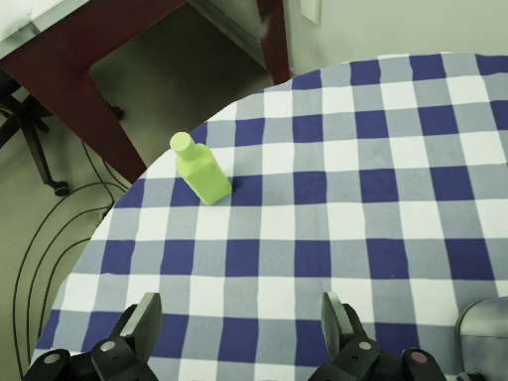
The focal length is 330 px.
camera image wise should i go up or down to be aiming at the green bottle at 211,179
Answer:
Up
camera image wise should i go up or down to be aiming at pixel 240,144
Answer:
Up
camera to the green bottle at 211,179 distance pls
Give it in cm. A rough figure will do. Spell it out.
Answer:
Thirty-seven centimetres
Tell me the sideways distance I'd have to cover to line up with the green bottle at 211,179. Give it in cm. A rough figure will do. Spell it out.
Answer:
Four centimetres left
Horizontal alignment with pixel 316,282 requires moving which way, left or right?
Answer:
Right
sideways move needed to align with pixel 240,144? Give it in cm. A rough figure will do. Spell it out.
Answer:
One centimetre left
